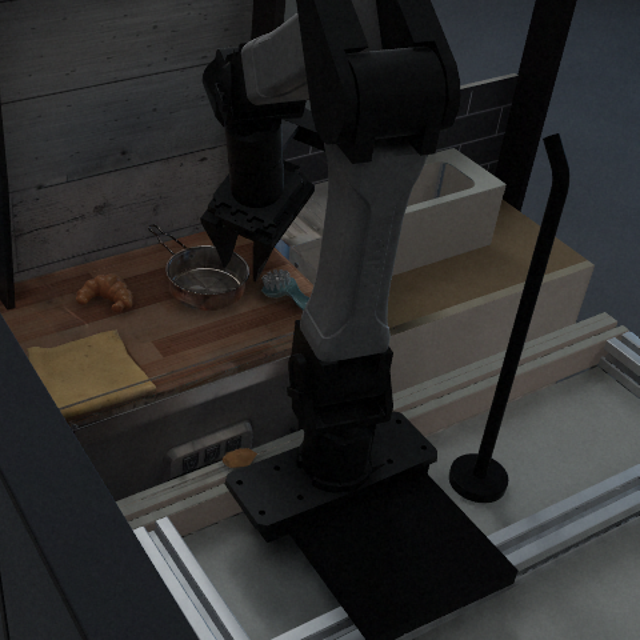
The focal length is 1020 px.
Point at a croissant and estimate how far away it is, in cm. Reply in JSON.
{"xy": [108, 284], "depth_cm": 117.0}
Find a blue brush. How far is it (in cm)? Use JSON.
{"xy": [274, 284], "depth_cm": 119.2}
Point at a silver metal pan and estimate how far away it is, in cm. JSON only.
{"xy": [196, 271], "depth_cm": 123.4}
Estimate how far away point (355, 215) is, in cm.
76.9
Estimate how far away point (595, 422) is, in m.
1.124
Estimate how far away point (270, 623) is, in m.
0.904
